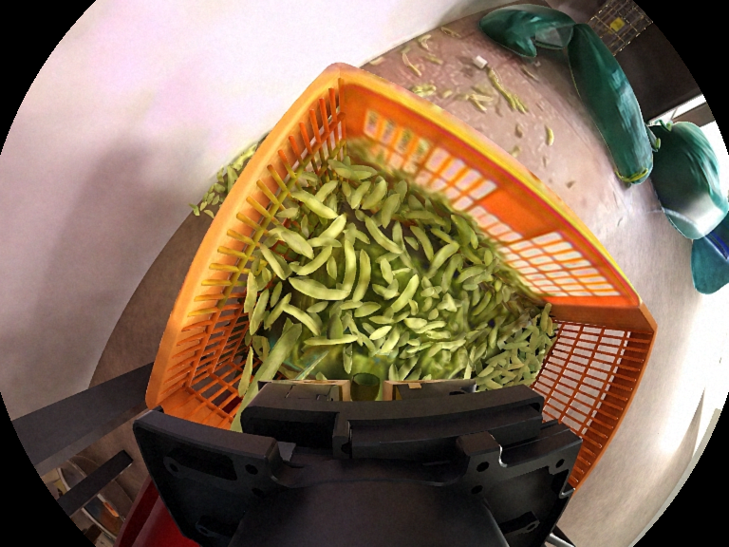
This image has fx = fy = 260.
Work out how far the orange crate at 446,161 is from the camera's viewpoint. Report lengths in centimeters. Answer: 22.9 cm.
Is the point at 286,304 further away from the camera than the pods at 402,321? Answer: Nope.
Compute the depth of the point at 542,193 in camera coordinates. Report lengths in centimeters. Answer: 18.7 cm.
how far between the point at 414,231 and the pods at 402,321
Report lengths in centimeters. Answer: 9.8 cm.
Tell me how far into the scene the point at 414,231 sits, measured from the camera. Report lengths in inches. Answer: 11.0 in.
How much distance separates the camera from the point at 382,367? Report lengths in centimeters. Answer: 28.0 cm.
